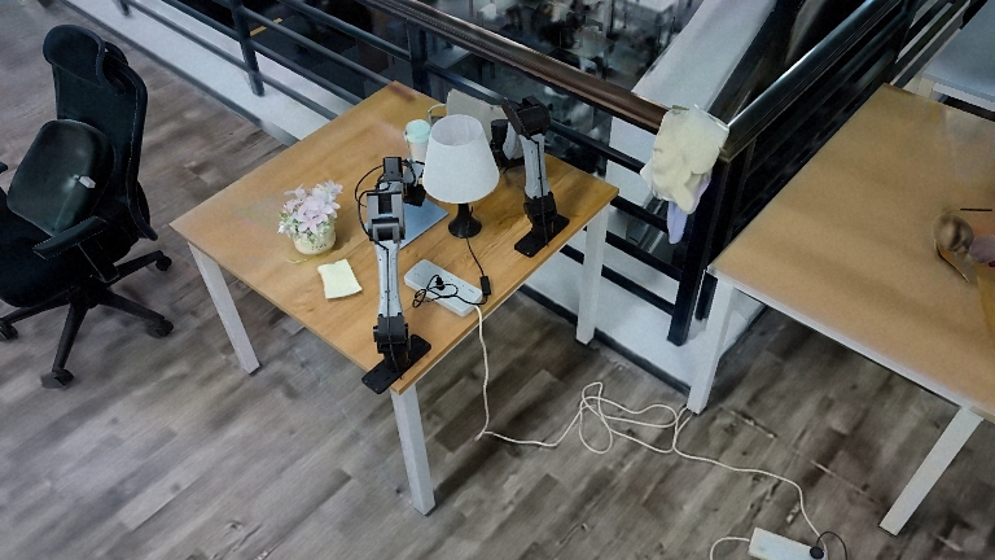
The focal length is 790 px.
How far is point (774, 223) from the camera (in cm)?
245.9
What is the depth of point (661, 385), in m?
2.946
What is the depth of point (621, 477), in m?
2.691
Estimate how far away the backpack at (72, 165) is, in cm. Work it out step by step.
Physical size ≈ 41.3 cm
Opposite edges: (37, 226), (95, 128)
Apparent size = √((95 - 37)² + (226 - 128)²) = 114 px
Depth = focal length · physical size / apparent size = 790 · 41.3 / 114 = 286.2 cm
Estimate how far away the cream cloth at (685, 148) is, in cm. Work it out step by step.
Physical size ≈ 30.1 cm
Opposite edges: (663, 199), (703, 109)
Apparent size = √((703 - 663)² + (199 - 109)²) = 98 px
Depth = focal length · physical size / apparent size = 790 · 30.1 / 98 = 242.6 cm
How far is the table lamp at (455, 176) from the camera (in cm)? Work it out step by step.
Physical size ≈ 21.0 cm
Opposite edges: (425, 188), (494, 163)
Apparent size = √((494 - 425)² + (188 - 163)²) = 73 px
Depth = focal length · physical size / apparent size = 790 · 21.0 / 73 = 227.3 cm
